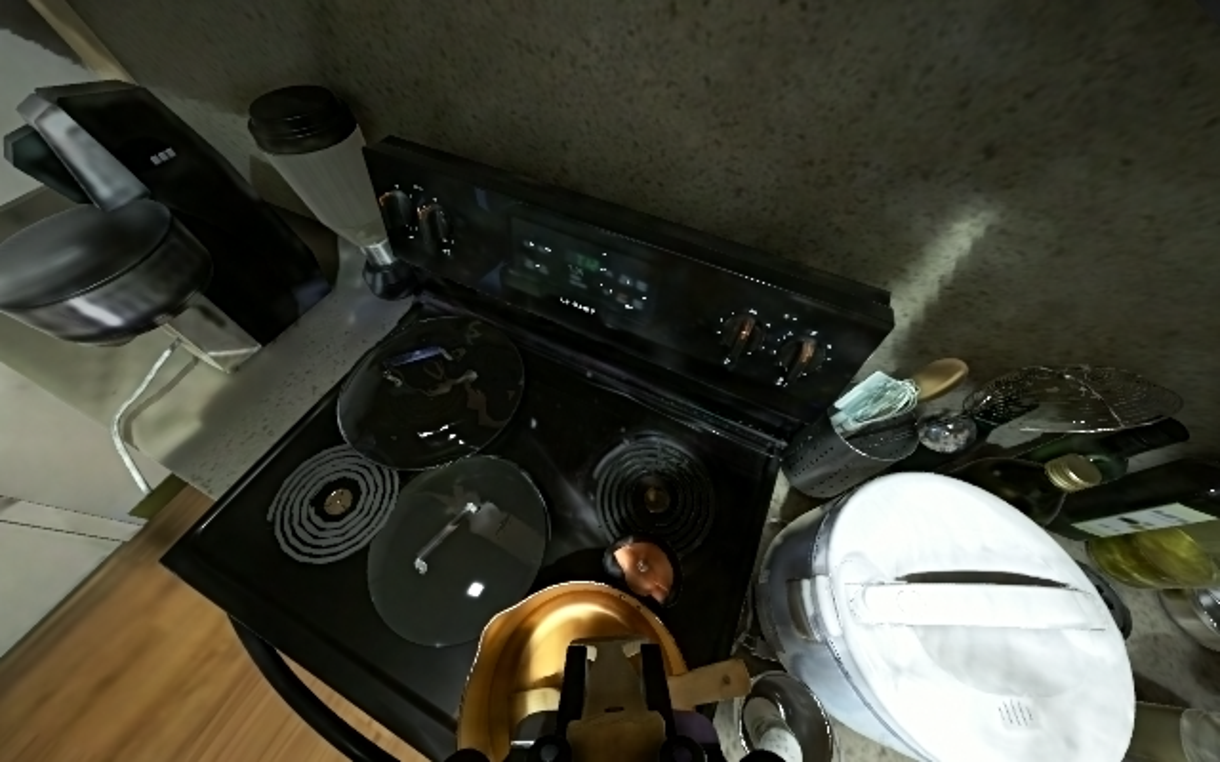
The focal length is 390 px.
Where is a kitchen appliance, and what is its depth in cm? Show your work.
Pixel: (113, 155)
Endpoints: (47, 334), (231, 163)
Apparent size = sqrt((231 - 47)**2 + (334 - 163)**2) = 251 px
Real size ~ 34.6 cm
Distance from the camera = focal length * real size / apparent size = 390 * 34.6 / 251 = 53.8 cm
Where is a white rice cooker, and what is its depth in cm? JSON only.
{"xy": [866, 581], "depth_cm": 37.1}
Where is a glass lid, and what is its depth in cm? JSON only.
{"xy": [450, 364], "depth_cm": 67.3}
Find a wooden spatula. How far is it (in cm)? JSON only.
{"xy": [696, 690], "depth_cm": 36.7}
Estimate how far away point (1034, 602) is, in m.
0.339
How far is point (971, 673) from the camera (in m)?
0.344
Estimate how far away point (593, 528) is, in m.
0.593
